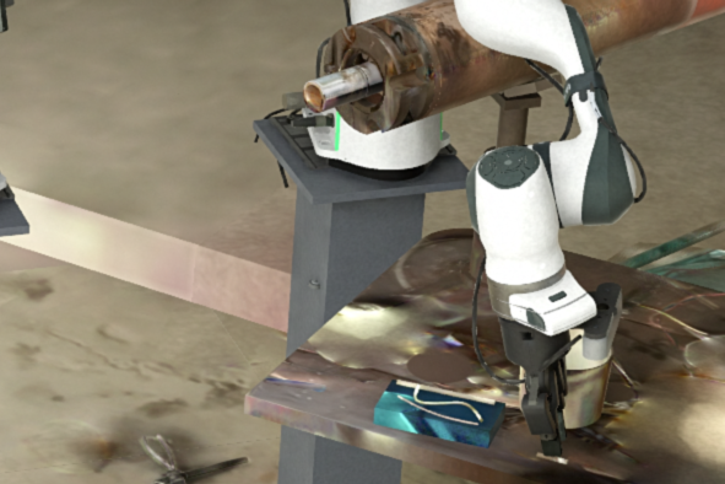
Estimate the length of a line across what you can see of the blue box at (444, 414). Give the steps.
Real size ≈ 14.3 cm
Edge pixels: (379, 400), (500, 426)
Size in pixels = √((500 − 379)² + (426 − 400)²) = 124 px
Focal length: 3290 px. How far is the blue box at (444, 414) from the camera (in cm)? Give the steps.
Distance = focal length × real size ÷ size in pixels = 3290 × 14.3 ÷ 124 = 379.4 cm
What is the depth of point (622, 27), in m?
4.014
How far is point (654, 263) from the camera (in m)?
4.573
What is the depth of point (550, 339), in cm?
365.1
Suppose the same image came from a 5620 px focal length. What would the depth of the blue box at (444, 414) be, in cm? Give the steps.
Distance = focal length × real size ÷ size in pixels = 5620 × 14.3 ÷ 124 = 648.1 cm
